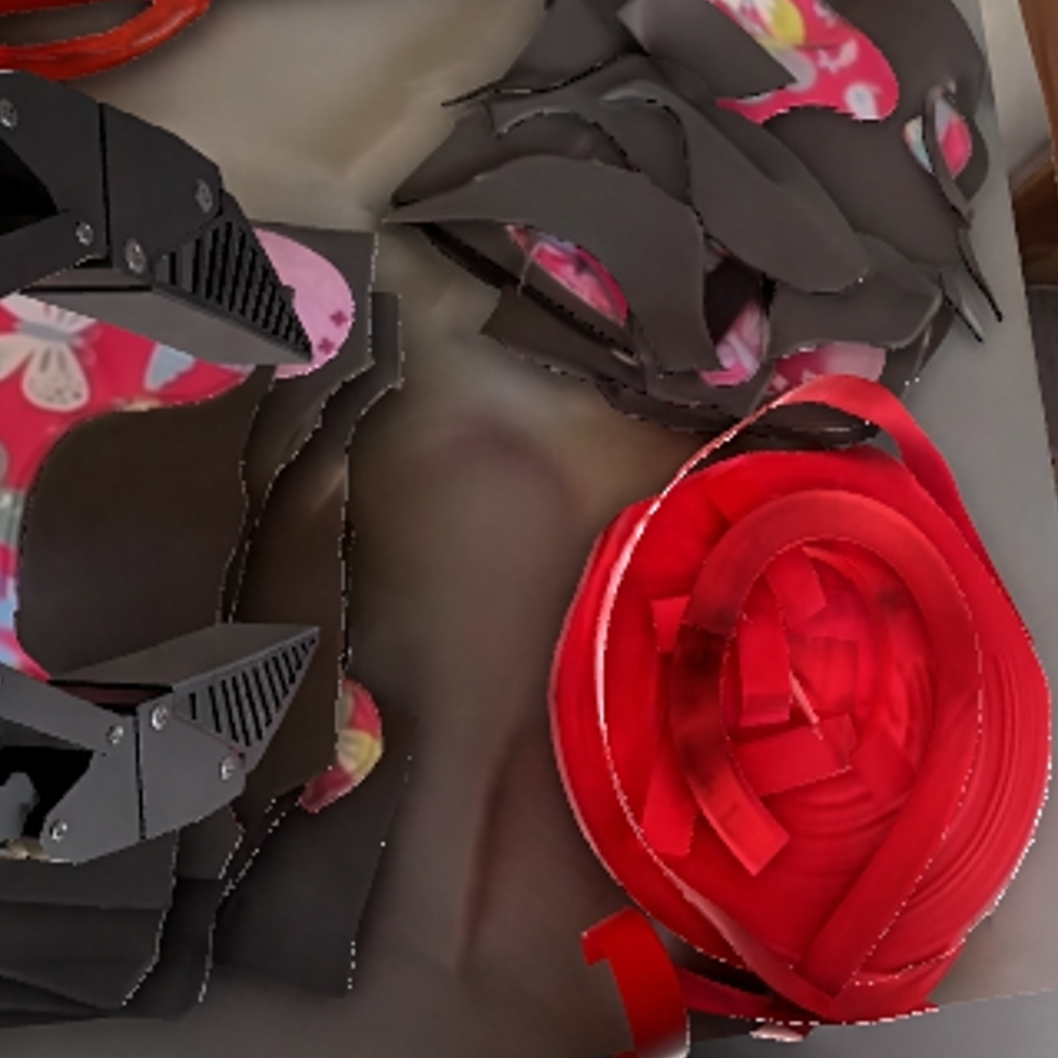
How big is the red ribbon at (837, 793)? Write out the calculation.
Actual span ≈ 21.4 cm
Edges: (676, 471), (935, 987)
Span in the image = √((935 - 676)² + (987 - 471)²) = 577 px
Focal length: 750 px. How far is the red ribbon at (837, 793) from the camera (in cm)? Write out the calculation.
Distance from the camera = focal length · actual span / span in the image = 750 · 21.4 / 577 = 27.8 cm
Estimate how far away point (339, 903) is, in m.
0.256
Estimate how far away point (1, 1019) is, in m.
0.227
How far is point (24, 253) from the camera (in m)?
0.098
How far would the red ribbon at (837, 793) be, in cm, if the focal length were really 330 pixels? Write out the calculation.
Distance from the camera = focal length · actual span / span in the image = 330 · 21.4 / 577 = 12.2 cm
